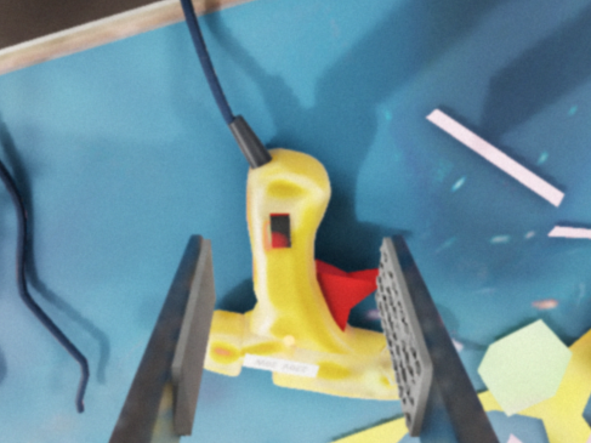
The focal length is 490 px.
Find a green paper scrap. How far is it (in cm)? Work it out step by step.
Pixel: (535, 350)
Opposite edges: (488, 388), (566, 346)
Apparent size = sqrt((566 - 488)^2 + (388 - 346)^2) = 89 px
Physical size: about 4.2 cm
Depth = focal length * physical size / apparent size = 490 * 4.2 / 89 = 23.1 cm
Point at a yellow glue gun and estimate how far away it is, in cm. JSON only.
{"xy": [283, 211], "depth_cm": 17.0}
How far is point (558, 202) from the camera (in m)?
0.193
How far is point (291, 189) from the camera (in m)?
0.165
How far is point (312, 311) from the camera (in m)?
0.194
